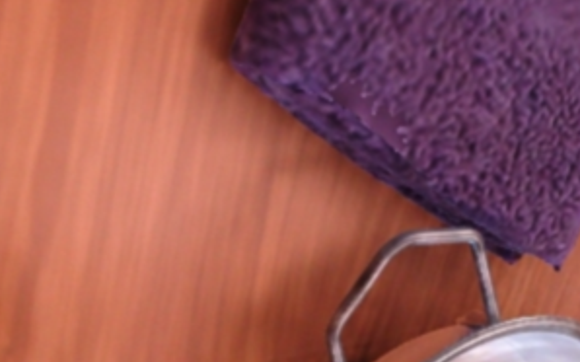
From where the picture was taken, the surface at (119, 199) is about 11.8 cm away.
From the look of it, the surface at (207, 306) is 13.4 cm from the camera.
From the viewpoint of this photo, the surface at (359, 119) is 13.1 cm away.
Measured point to point, the surface at (289, 312) and the surface at (207, 306) are 2.0 cm apart.
Of the surface at (378, 298) and the surface at (238, 45), the more distant from the viewpoint is the surface at (378, 298).
In camera coordinates, the surface at (289, 312) has a depth of 14.6 cm.
The distance between the lens and the surface at (376, 298) is 16.0 cm.
